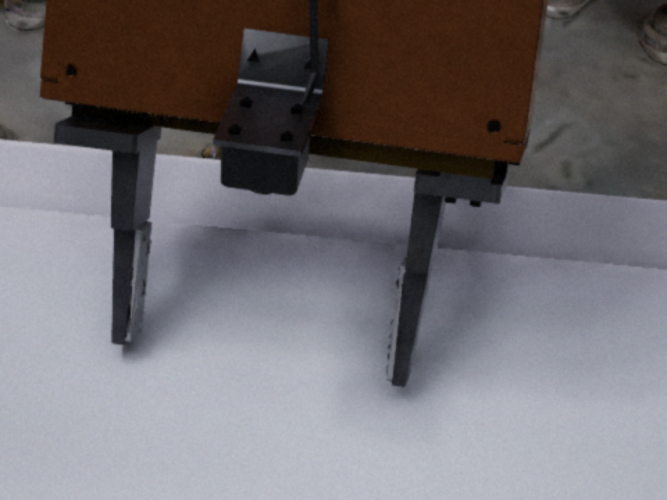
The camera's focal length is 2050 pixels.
Tell me the distance from the camera to the spot at pixel [71, 275]. [inches]
28.2
What's the distance to the spot at pixel [89, 127] from the camera position in inches?
26.0
What's the depth of the spot at pixel [462, 440] in this frame in inches?
26.1
Estimate, in the real 3D scene, the distance from the spot at pixel [370, 389] to the spot at pixel [45, 360]. [inches]
4.3
The spot at pixel [261, 454] — depth in inches?
25.8
